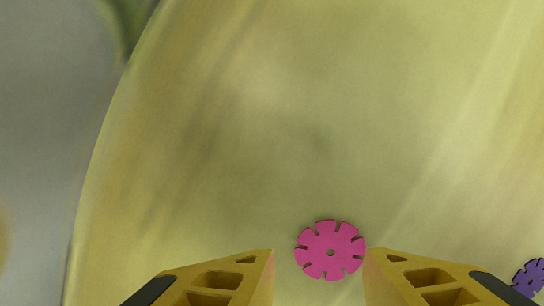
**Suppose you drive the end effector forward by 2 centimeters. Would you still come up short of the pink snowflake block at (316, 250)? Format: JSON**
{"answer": true}

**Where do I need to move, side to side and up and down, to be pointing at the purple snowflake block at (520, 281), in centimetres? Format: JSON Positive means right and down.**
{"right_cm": 12.4, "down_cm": 5.8}

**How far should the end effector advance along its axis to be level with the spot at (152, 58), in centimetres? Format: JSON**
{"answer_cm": 5.8}

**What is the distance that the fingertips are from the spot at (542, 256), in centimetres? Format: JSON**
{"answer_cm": 14.8}

